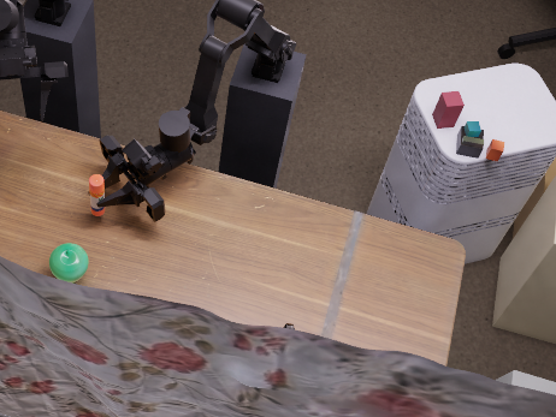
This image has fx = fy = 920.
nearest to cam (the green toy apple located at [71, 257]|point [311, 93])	the green toy apple located at [71, 257]
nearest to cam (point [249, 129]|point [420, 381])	point [420, 381]
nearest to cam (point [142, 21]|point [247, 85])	point [247, 85]
